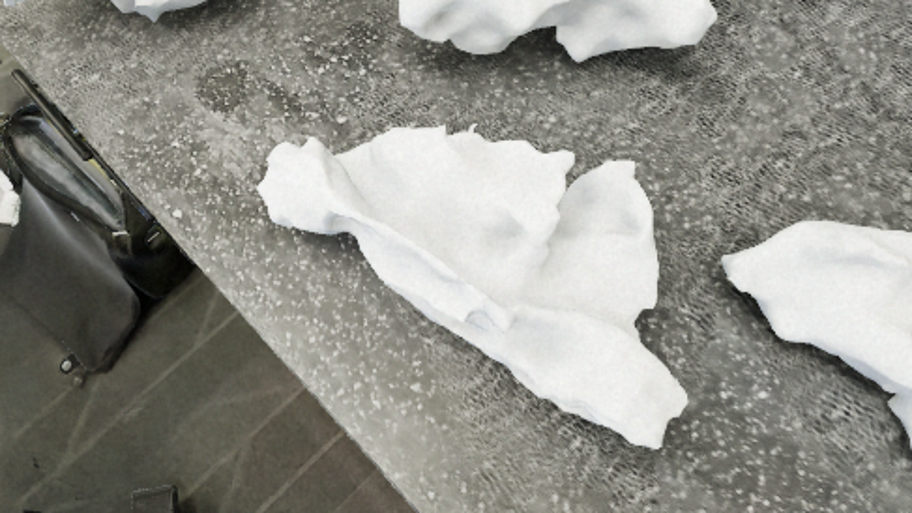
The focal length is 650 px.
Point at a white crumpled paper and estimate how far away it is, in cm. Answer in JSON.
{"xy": [459, 227], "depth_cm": 26.5}
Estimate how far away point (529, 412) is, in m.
0.268
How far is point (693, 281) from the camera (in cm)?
28.3
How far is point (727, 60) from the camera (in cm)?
32.6
